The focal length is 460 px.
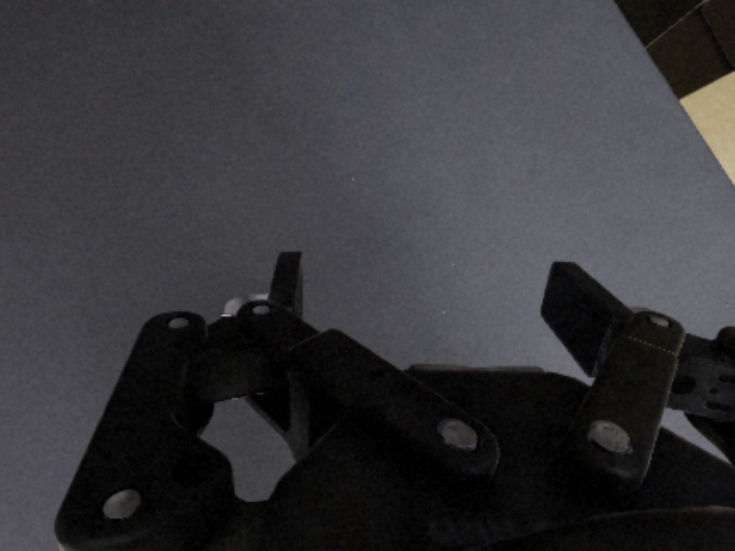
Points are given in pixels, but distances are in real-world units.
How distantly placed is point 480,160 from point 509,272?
84 millimetres

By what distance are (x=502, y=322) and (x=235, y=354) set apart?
269 millimetres

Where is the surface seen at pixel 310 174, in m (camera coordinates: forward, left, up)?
(0.345, 0.044, 0.077)

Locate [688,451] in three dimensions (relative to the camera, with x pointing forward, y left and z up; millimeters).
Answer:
(83, -55, -30)

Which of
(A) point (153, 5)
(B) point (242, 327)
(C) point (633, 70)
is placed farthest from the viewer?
(A) point (153, 5)

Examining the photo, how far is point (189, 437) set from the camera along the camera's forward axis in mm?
73

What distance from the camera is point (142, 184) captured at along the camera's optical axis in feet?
1.17

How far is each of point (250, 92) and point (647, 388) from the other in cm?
33.4

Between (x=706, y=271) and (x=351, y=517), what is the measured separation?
0.35m

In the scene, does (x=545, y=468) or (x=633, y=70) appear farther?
(x=633, y=70)

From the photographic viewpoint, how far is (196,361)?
0.338 ft

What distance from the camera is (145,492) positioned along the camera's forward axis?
0.06 meters

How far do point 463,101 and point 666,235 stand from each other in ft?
0.55

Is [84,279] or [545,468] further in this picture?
[84,279]

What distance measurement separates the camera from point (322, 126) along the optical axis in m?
0.34

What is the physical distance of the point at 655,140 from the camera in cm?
32.5

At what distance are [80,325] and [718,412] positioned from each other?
0.41m

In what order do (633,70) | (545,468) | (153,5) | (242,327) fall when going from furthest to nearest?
(153,5), (633,70), (242,327), (545,468)

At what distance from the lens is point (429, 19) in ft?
1.09

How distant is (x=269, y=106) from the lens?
0.34 metres

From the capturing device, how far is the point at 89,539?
0.06 metres

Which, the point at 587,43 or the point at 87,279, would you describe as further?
the point at 87,279

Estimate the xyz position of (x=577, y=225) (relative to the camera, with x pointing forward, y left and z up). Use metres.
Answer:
(0.333, -0.148, 0.035)
